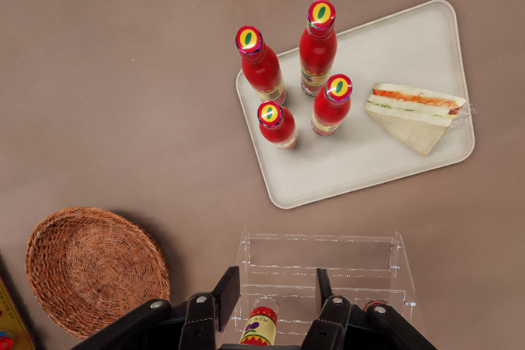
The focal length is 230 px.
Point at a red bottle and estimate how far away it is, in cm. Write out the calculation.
Pixel: (269, 308)
Edges: (248, 319), (277, 324)
Size in pixels = sqrt((277 - 248)^2 + (324 - 319)^2) = 29 px
Physical size: about 4.6 cm
Distance = focal length * physical size / size in pixels = 230 * 4.6 / 29 = 36.5 cm
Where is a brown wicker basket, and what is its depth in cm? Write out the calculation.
Pixel: (135, 298)
Edges: (33, 292), (153, 236)
Size in pixels = sqrt((153 - 33)^2 + (292 - 236)^2) = 132 px
Physical size: about 26.5 cm
Distance = focal length * physical size / size in pixels = 230 * 26.5 / 132 = 46.2 cm
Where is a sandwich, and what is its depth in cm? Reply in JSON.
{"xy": [398, 116], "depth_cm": 35.4}
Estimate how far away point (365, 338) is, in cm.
10.0
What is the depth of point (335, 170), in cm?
43.5
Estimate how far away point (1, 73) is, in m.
0.442
